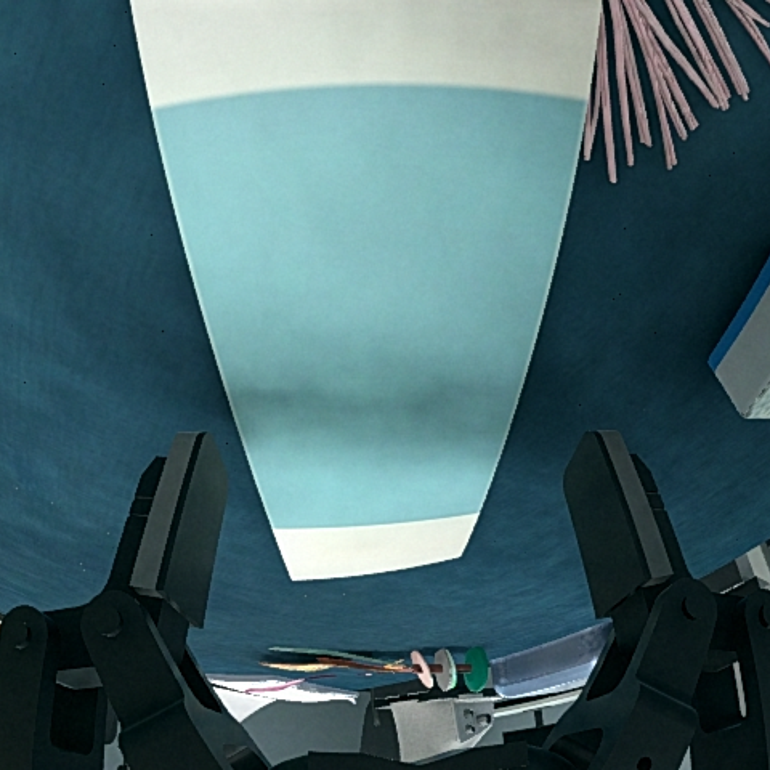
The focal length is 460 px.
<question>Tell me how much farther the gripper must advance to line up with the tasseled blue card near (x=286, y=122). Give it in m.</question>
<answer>About 0.006 metres</answer>
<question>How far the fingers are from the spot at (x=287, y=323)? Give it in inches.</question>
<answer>About 1.4 inches</answer>
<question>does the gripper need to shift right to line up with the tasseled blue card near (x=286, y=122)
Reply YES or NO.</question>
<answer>NO</answer>
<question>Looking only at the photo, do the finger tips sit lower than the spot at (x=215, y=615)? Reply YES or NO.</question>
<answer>NO</answer>
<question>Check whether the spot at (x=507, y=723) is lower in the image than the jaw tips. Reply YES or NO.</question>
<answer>YES</answer>
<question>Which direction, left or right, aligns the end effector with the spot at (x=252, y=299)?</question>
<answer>Left</answer>
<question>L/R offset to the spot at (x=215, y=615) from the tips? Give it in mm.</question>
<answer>Left 103 millimetres</answer>
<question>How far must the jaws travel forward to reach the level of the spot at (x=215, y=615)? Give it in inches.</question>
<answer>About 0.6 inches</answer>
